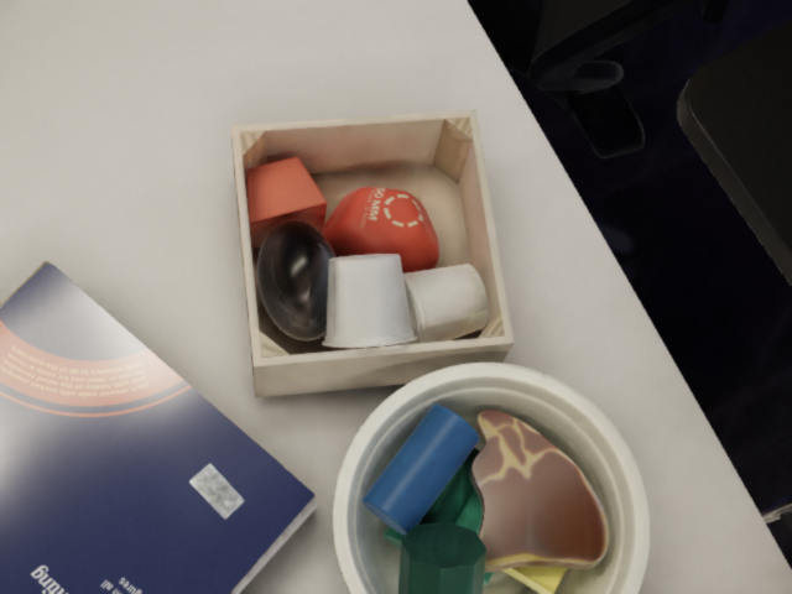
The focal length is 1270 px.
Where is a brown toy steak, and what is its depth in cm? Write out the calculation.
Location: (512, 496)
Endpoints: (536, 430), (541, 566)
Span in pixels = √((541 - 536)² + (566 - 430)²) = 136 px
Physical span ≈ 6.8 cm
Depth = focal length · physical span / span in pixels = 1270 · 6.8 / 136 = 63.5 cm
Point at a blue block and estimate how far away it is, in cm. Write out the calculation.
Location: (420, 473)
Endpoints: (382, 521), (460, 417)
Span in pixels = √((460 - 382)² + (521 - 417)²) = 130 px
Physical span ≈ 6.4 cm
Depth = focal length · physical span / span in pixels = 1270 · 6.4 / 130 = 62.5 cm
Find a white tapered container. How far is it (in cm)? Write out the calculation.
Location: (353, 319)
Endpoints: (326, 303), (407, 298)
Span in pixels = √((407 - 326)² + (303 - 298)²) = 81 px
Physical span ≈ 4.1 cm
Depth = focal length · physical span / span in pixels = 1270 · 4.1 / 81 = 64.3 cm
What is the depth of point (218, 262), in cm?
70.0
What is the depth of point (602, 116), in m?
0.976
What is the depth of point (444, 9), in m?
0.766
